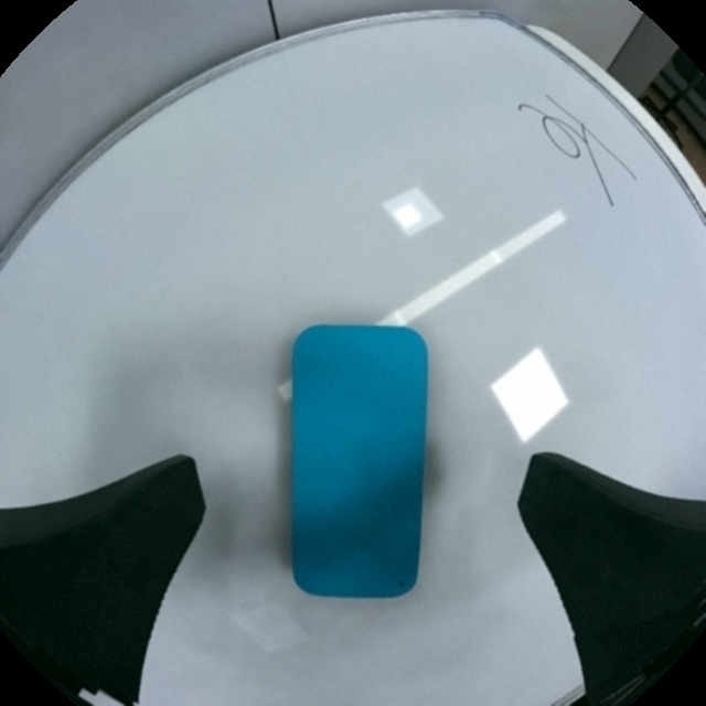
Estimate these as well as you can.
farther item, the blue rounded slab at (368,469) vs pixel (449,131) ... pixel (449,131)
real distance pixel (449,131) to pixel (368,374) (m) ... 0.150
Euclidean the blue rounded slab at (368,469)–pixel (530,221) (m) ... 0.144
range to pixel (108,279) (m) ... 0.135
